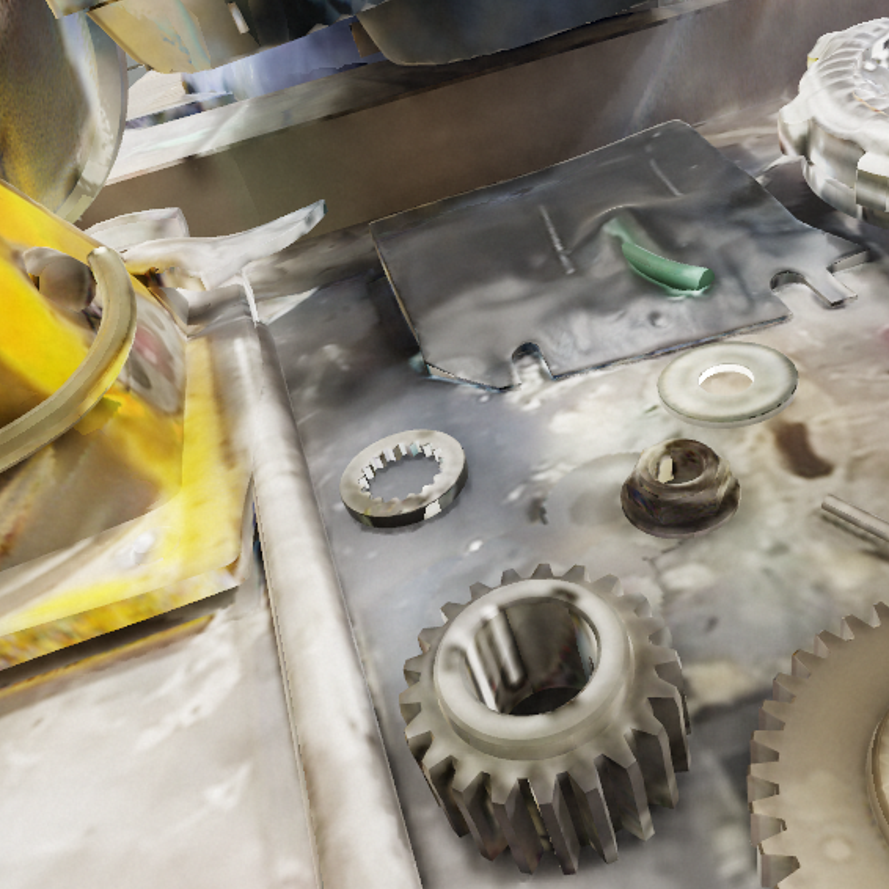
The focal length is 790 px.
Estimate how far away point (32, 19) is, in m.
0.214
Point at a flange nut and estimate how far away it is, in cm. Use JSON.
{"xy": [668, 511], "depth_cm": 14.0}
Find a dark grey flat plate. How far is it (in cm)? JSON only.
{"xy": [569, 310], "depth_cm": 19.8}
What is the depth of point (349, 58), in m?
0.313
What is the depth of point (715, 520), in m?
0.140
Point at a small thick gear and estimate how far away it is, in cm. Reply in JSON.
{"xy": [602, 740], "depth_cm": 9.5}
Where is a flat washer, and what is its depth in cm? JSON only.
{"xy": [742, 410], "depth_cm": 16.1}
